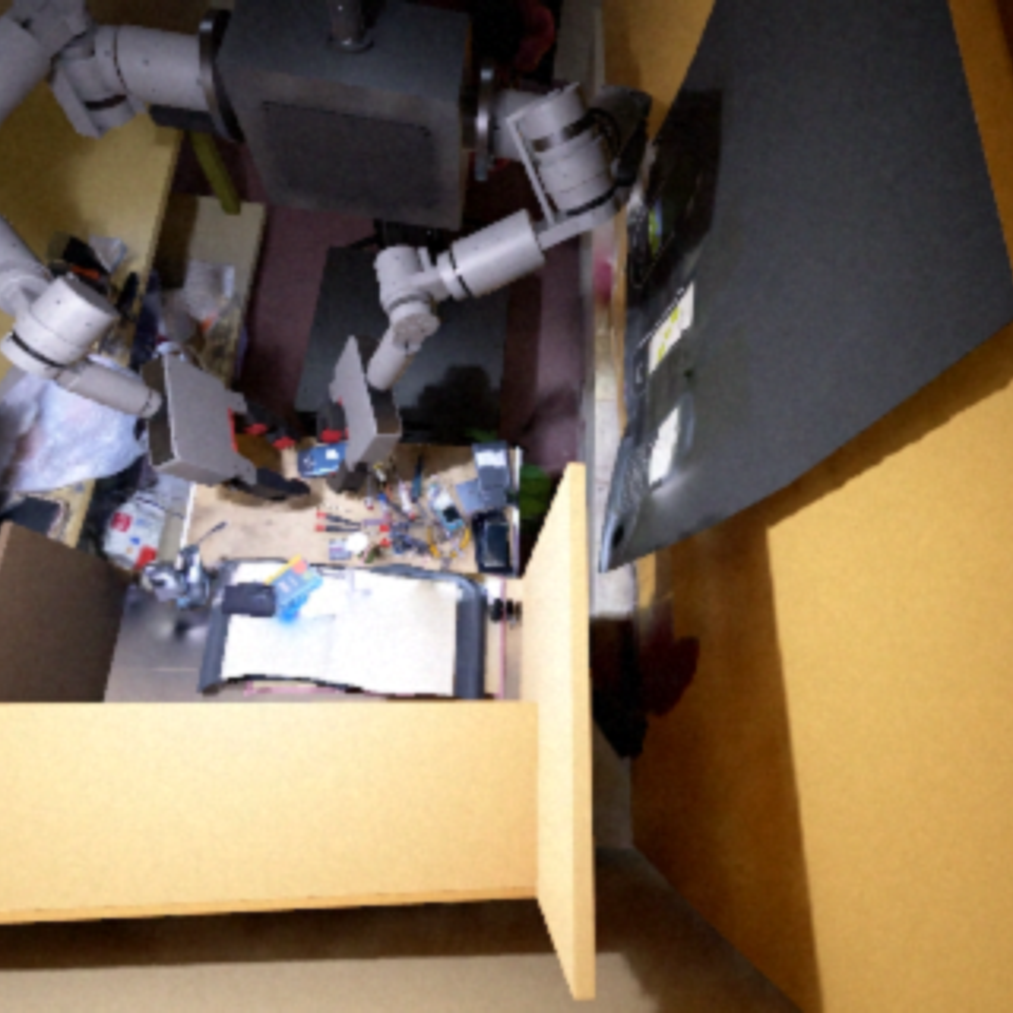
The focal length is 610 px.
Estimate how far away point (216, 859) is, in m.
0.654
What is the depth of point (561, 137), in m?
0.687
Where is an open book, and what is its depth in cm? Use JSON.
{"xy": [432, 615], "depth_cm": 96.5}
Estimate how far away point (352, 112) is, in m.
0.861
